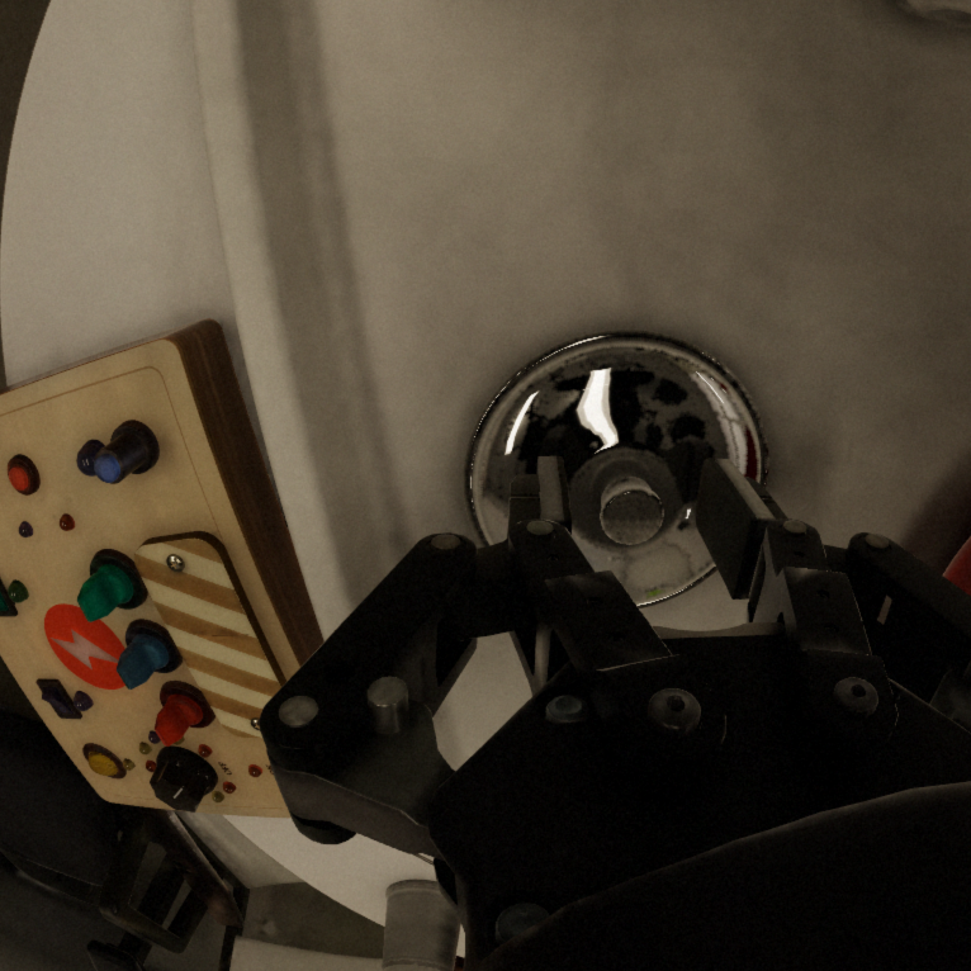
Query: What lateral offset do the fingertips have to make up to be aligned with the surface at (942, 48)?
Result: right 9.7 cm
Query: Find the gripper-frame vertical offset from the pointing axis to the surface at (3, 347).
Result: up 4.1 cm
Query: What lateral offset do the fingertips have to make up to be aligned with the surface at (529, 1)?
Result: left 2.9 cm
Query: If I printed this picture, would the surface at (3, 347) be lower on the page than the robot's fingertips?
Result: no
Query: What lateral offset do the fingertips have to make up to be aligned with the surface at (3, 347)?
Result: left 21.6 cm
